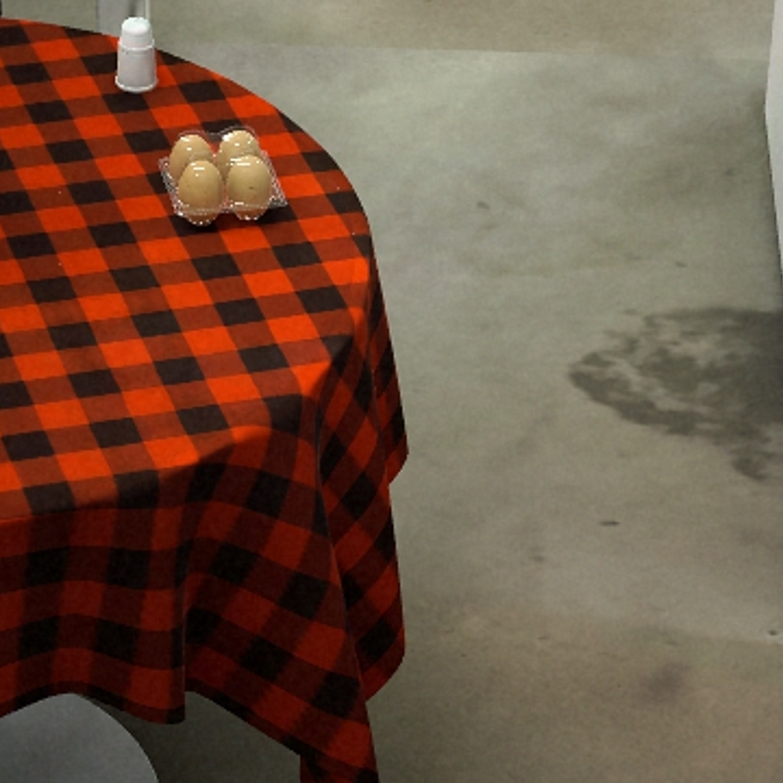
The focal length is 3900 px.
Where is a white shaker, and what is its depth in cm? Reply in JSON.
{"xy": [127, 77], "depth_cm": 399.9}
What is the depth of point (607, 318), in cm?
503.1
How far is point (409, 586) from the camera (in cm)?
455.2
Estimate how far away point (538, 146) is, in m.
5.37
